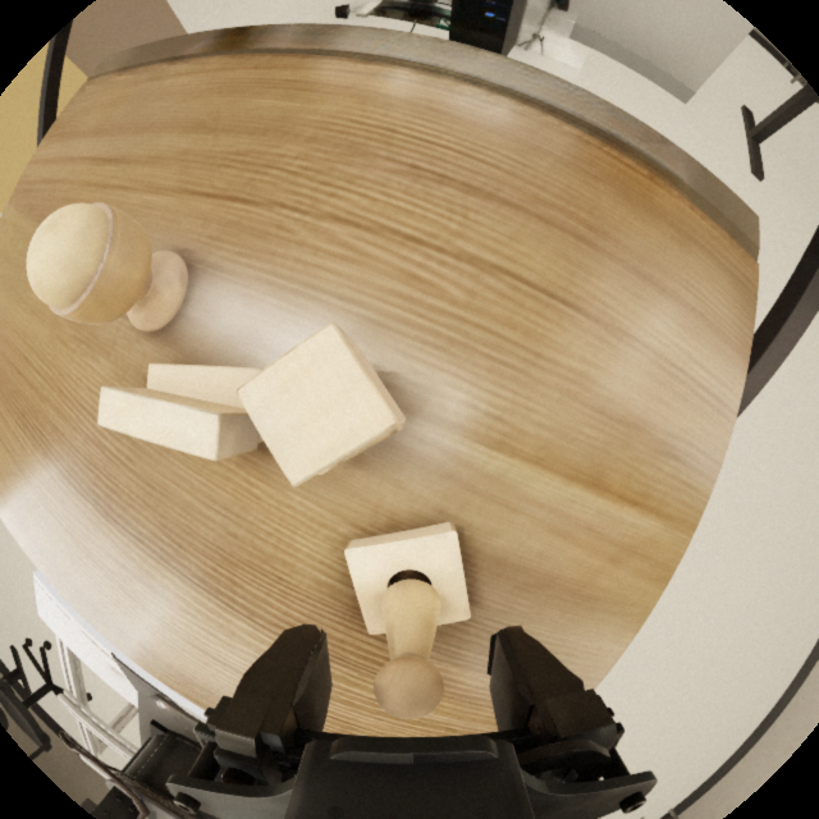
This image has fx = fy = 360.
**Question:** Give the along-axis distance from the fingertip plane to the wooden egg cup. Use a full sentence.
**Answer:** Looking down the gripper's axis, the fingertips are behind the wooden egg cup by 37 mm.

**Question:** Suppose you drive the end effector forward by 70 mm. Would you still come up short of the square block located at 394,550?
**Answer:** No.

**Question:** how far ahead along the gripper direction is the spot at 659,511
Use a full sentence.
**Answer:** Moving straight along its axis, the tool tip reaches the level of the spot at 659,511 after 45 mm.

**Question:** Give me the in-plane correction for aiming the gripper at the wooden egg cup. Use a full sentence.
**Answer:** For a straight-on approach to the wooden egg cup, shift the end effector 116 mm left and 135 mm up.

**Question:** How far the fingers are from the spot at 460,53? Use a full sentence.
**Answer:** The spot at 460,53 is located 298 mm from the end effector's fingertips.

